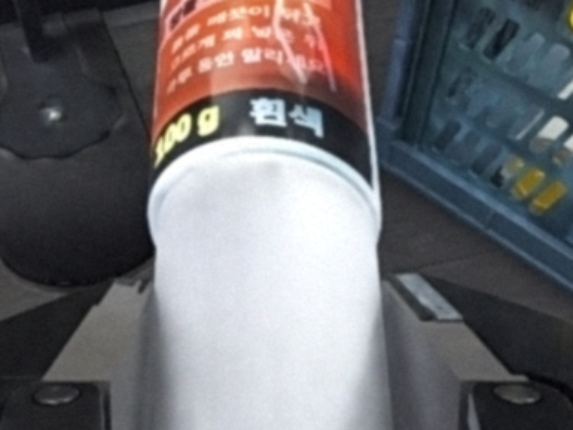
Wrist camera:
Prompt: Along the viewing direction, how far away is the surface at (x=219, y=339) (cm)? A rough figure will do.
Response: 8 centimeters

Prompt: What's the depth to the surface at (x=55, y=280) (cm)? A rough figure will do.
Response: 30 centimeters

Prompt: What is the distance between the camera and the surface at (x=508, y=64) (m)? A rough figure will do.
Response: 0.39 meters

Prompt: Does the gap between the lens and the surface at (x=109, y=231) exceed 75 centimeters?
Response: No

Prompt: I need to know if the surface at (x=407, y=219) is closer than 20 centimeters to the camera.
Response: No

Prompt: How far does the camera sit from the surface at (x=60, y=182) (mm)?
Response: 332 millimeters

